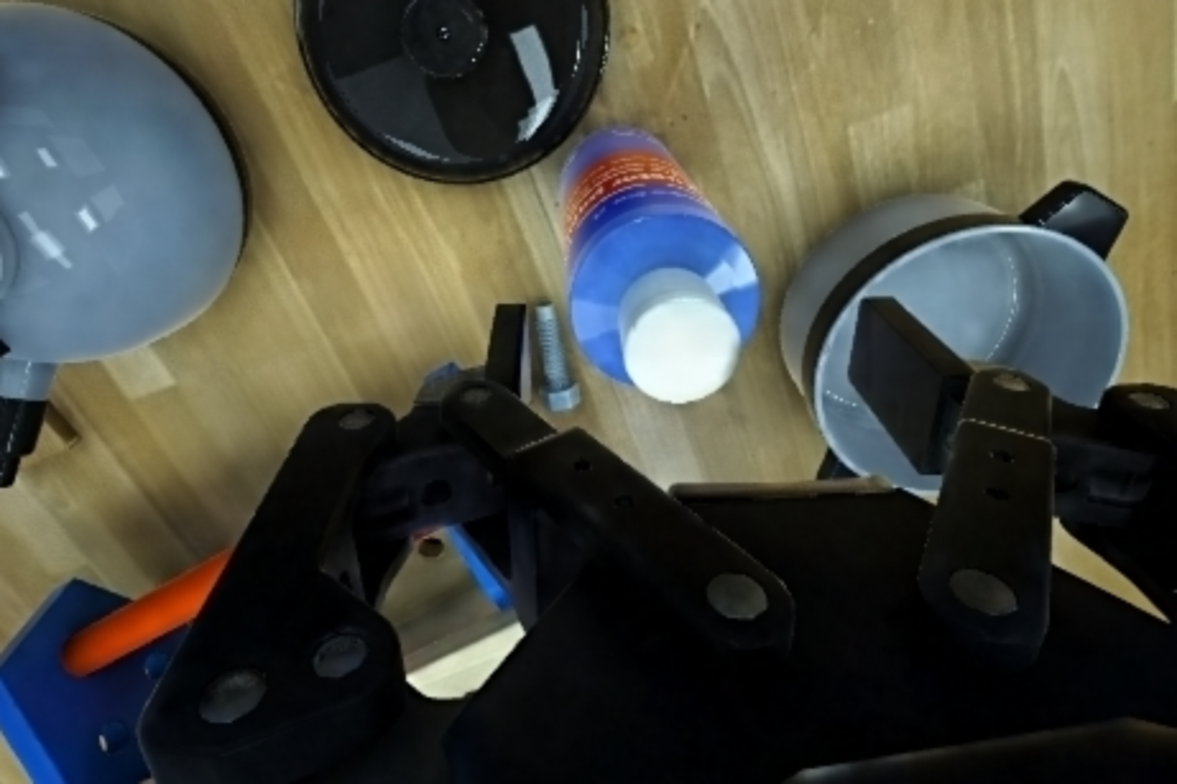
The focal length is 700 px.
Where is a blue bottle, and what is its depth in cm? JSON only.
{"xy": [616, 167], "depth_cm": 23.0}
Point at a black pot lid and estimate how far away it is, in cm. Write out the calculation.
Location: (476, 1)
Endpoints: (293, 24), (609, 24)
Apparent size = 609 - 293 = 316 px
True size ≈ 12.2 cm
Depth = focal length * true size / apparent size = 700 * 12.2 / 316 = 27.0 cm
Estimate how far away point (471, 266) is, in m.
0.33
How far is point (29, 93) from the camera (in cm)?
22.5
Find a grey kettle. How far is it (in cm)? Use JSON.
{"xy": [34, 261], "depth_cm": 23.1}
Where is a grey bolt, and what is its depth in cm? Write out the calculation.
Location: (555, 369)
Endpoints: (556, 314), (560, 411)
Apparent size = sqrt((560 - 556)^2 + (411 - 314)^2) = 97 px
True size ≈ 4.7 cm
Depth = focal length * true size / apparent size = 700 * 4.7 / 97 = 33.9 cm
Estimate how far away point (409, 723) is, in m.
0.07
